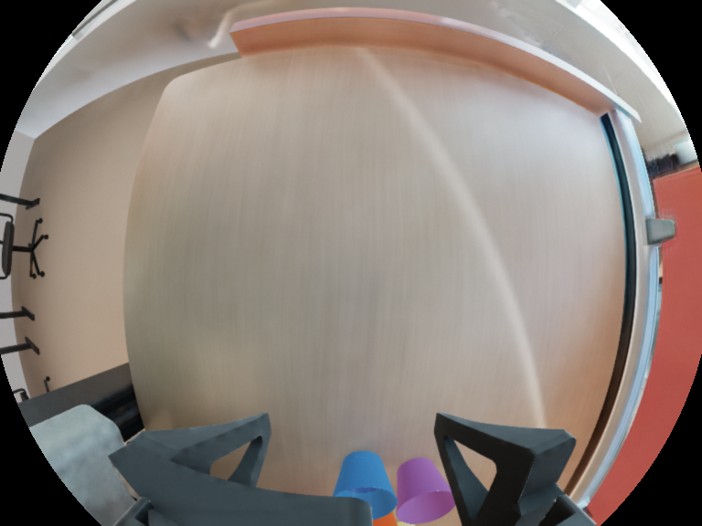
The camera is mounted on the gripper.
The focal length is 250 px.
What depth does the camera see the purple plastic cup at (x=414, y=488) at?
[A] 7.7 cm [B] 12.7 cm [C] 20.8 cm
[C] 20.8 cm
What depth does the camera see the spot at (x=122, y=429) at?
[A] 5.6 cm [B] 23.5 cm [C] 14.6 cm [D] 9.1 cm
[B] 23.5 cm
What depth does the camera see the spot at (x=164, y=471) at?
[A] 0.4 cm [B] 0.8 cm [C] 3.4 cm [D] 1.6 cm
[C] 3.4 cm
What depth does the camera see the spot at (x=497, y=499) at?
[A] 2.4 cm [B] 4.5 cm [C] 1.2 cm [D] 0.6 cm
[B] 4.5 cm
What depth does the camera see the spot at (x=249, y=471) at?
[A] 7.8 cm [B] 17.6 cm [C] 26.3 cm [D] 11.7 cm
[A] 7.8 cm
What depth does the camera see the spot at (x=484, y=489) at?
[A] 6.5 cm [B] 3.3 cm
[A] 6.5 cm
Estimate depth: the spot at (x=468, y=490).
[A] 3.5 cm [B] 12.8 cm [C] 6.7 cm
[C] 6.7 cm
